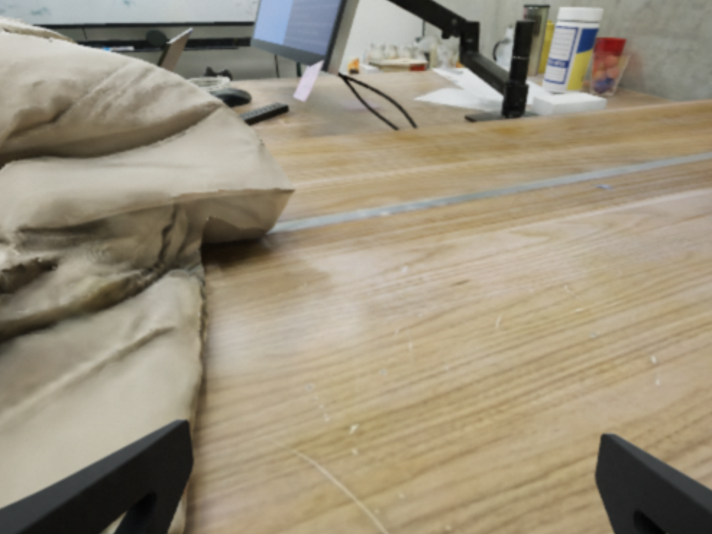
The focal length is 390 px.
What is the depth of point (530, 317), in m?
0.286
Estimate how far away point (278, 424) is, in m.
0.215
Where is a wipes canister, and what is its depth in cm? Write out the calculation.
Location: (575, 52)
Endpoints: (551, 44), (591, 53)
Size in pixels = sqrt((591 - 551)**2 + (53 - 44)**2) = 41 px
Physical size ~ 10.5 cm
Depth = focal length * physical size / size in pixels = 390 * 10.5 / 41 = 99.9 cm
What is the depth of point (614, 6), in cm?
116.3
